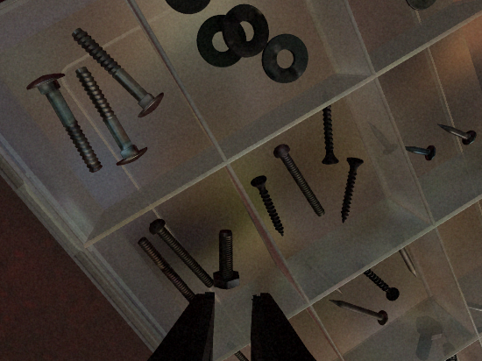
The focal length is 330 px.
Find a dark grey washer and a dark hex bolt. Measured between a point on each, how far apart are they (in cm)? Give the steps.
Dark grey washer: pixel (300, 56), depth ≈ 11.2 cm
Dark hex bolt: pixel (225, 271), depth ≈ 12.1 cm
Difference in the image plane ≈ 8.1 cm
Depth difference = 12.1 - 11.2 = 0.9 cm
Total distance = sqrt(difference in the image plane^2 + depth difference^2) = sqrt(8.1^2 + 0.9^2) = 8.1 cm
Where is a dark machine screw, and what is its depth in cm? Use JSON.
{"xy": [159, 258], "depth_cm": 11.9}
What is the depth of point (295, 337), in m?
0.066
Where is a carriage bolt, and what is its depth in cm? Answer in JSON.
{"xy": [101, 55], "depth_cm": 9.8}
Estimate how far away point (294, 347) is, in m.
0.062
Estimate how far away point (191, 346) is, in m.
0.063
